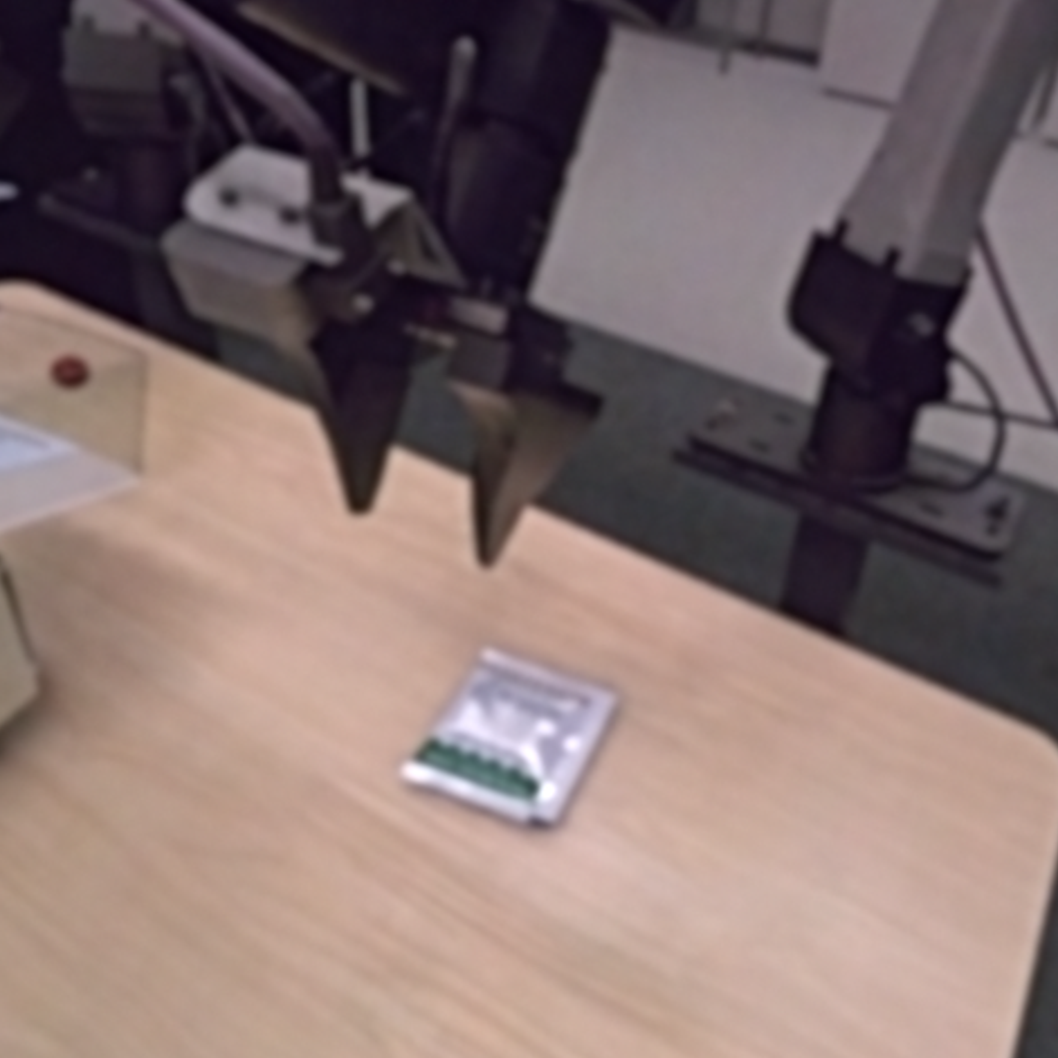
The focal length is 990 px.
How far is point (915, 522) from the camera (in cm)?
57.0
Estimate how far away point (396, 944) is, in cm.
36.3
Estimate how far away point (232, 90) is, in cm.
171.3
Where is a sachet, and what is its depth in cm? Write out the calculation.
Position in the image: (506, 715)
Edges: (447, 711), (583, 763)
Size in pixels = √((583 - 447)² + (763 - 711)²) = 146 px
True size ≈ 6.5 cm
Distance from the camera = focal length × true size / size in pixels = 990 × 6.5 / 146 = 44.1 cm
